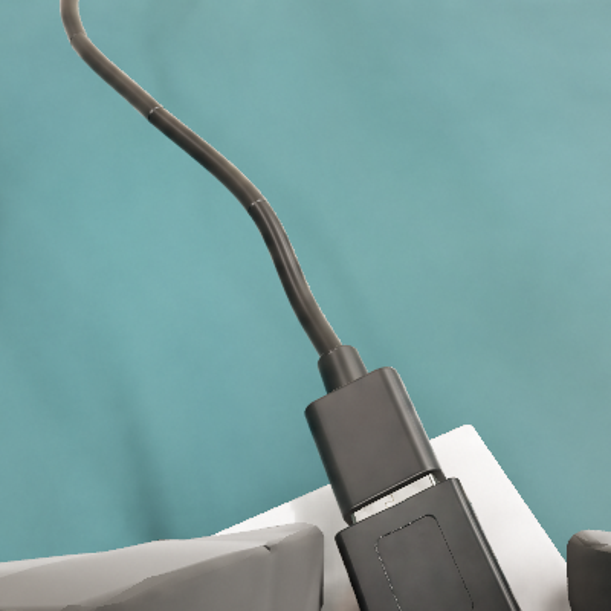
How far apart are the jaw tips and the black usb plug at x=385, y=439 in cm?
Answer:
1.9 centimeters
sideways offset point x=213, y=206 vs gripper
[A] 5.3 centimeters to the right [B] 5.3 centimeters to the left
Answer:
[B]
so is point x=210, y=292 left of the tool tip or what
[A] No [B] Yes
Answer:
[B]
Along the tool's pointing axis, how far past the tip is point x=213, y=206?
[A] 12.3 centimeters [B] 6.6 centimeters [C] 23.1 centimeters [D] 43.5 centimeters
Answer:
[A]
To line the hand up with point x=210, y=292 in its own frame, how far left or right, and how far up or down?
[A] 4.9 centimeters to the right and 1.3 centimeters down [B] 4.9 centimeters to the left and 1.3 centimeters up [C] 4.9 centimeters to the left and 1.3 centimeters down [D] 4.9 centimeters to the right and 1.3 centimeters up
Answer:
[B]
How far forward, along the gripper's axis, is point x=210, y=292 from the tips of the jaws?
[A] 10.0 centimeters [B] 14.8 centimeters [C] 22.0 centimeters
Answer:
[A]
